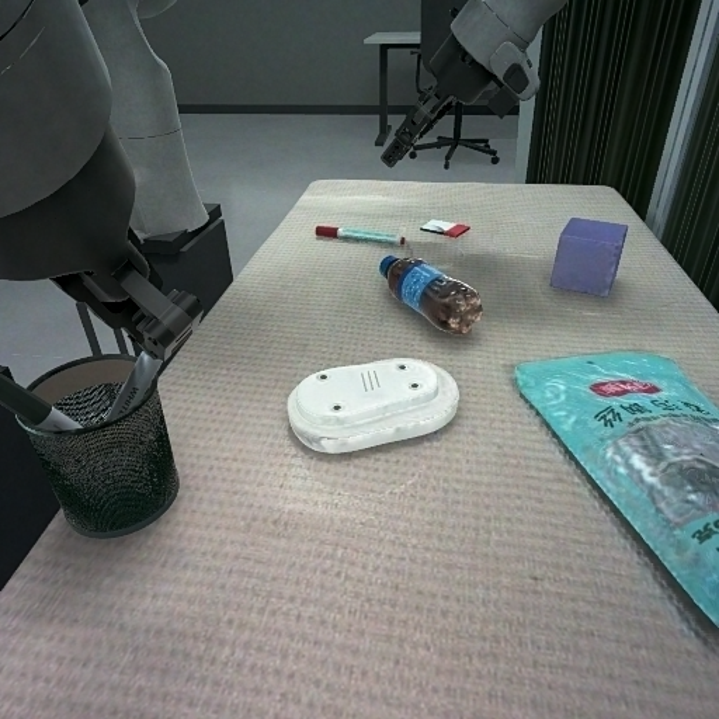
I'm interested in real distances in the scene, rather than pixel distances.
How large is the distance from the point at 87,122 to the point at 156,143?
69.5cm

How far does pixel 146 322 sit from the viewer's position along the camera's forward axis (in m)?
0.243

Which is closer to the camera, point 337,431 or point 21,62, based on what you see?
point 21,62

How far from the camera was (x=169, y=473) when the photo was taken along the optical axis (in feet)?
1.339

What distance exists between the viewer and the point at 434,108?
69.1 cm

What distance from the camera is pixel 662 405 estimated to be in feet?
1.507

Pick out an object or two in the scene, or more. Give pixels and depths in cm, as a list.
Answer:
- purple cube (580, 270): 67.3 cm
- marker (398, 240): 81.5 cm
- brown cola bottle (417, 284): 61.7 cm
- dark pen cup (84, 514): 37.9 cm

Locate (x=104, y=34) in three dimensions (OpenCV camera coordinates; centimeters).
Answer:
(-31.3, -39.9, 68.0)

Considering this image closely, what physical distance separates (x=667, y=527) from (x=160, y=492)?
34.9 centimetres

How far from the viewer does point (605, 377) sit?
51.9 cm

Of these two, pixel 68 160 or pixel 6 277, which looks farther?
pixel 6 277

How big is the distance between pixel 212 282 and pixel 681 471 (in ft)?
2.449

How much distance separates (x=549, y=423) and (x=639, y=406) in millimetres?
72

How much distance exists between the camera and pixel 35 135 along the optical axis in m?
0.148

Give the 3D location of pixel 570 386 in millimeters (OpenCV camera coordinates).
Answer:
(192, 25, 504)

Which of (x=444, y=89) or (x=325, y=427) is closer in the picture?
(x=325, y=427)

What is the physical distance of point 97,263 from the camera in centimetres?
21.2

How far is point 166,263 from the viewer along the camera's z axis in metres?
0.852
